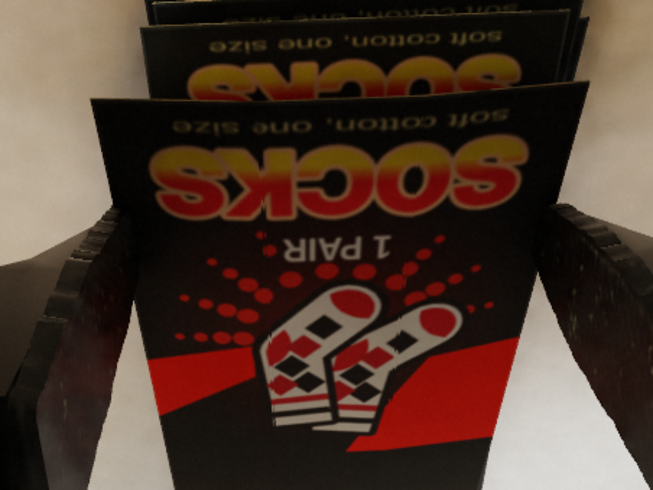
How far away does the sock tag located at (569, 74) sit from the point where this was shot in centimetres? Roughly is fine. ~14 centimetres
How far away does pixel (548, 5) sit from the point where this was shot in centimetres? Roughly is fine. ~13 centimetres
How far away does pixel (291, 221) sit from the point where this was shot in centimetres? Roughly is fine. ~12 centimetres
How far away does pixel (162, 260) sit from the point where this was shot in centimetres? Roughly is fine. ~13 centimetres
How far away does pixel (512, 278) sit from the point where this was shot in centimetres? Roughly is fine. ~14 centimetres
How far away does pixel (400, 470) sit from the point where this was shot in centimetres? Roughly is fine. ~17 centimetres
What depth would a depth sensor at the camera report for pixel (454, 451) in centimetres? Roughly is fine. ~17 centimetres
